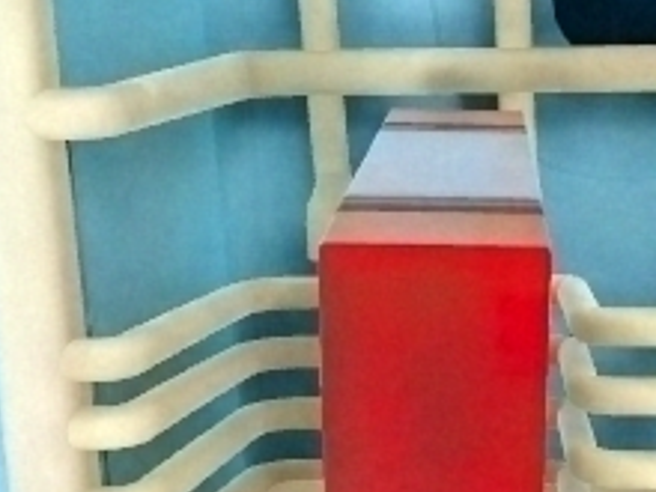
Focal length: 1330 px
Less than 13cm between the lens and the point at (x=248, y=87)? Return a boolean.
False

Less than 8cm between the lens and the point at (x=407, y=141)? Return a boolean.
False

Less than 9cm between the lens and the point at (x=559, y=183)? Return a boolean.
False

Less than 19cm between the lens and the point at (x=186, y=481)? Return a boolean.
True

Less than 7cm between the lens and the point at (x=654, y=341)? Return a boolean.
False

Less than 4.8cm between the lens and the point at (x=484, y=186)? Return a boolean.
False

